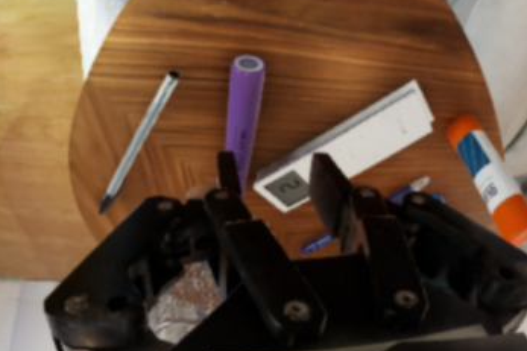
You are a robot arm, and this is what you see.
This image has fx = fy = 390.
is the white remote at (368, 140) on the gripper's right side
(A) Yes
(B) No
A
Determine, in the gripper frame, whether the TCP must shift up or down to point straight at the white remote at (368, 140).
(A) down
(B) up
A
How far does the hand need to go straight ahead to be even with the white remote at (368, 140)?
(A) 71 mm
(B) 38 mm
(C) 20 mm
A
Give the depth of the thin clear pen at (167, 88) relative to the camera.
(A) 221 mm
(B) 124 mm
A
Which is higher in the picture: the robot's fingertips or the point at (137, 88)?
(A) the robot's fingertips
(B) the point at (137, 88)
B
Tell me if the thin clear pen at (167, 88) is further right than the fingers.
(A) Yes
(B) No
B
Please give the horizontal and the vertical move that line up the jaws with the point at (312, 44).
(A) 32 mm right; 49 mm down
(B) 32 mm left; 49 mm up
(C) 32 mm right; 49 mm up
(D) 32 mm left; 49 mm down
C
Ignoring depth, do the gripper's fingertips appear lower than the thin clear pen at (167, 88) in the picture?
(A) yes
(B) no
A
